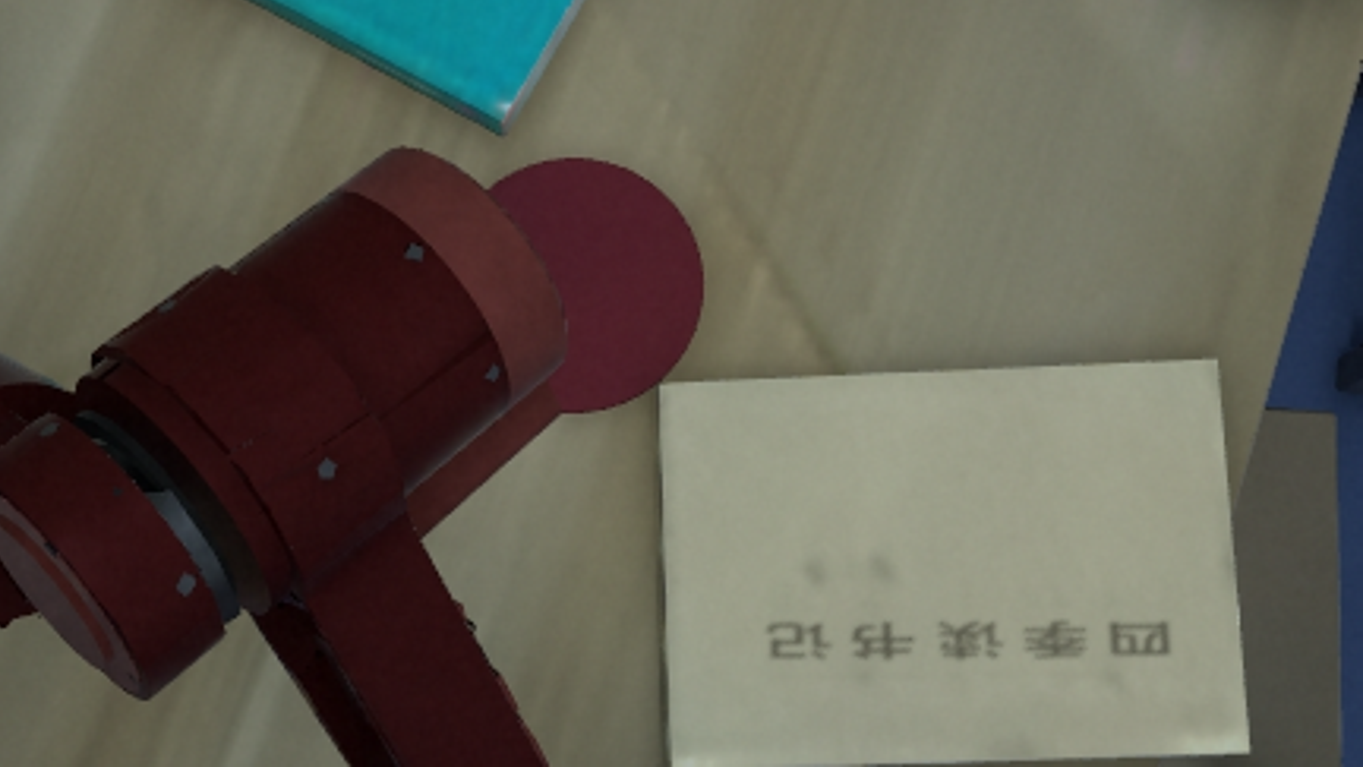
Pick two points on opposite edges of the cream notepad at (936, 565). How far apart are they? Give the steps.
Physical span ~ 18.4 cm
Endpoints: (663, 575), (1233, 556)
Span in pixels = sqrt((1233 - 663)**2 + (575 - 556)**2) = 570 px
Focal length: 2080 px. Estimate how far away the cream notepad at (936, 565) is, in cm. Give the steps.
Distance from the camera = focal length * physical span / span in pixels = 2080 * 18.4 / 570 = 67.1 cm
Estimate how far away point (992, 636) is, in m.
0.667
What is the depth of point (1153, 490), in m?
0.678
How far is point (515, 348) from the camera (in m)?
0.381
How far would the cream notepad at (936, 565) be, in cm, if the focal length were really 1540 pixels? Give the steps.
Distance from the camera = focal length * physical span / span in pixels = 1540 * 18.4 / 570 = 49.7 cm
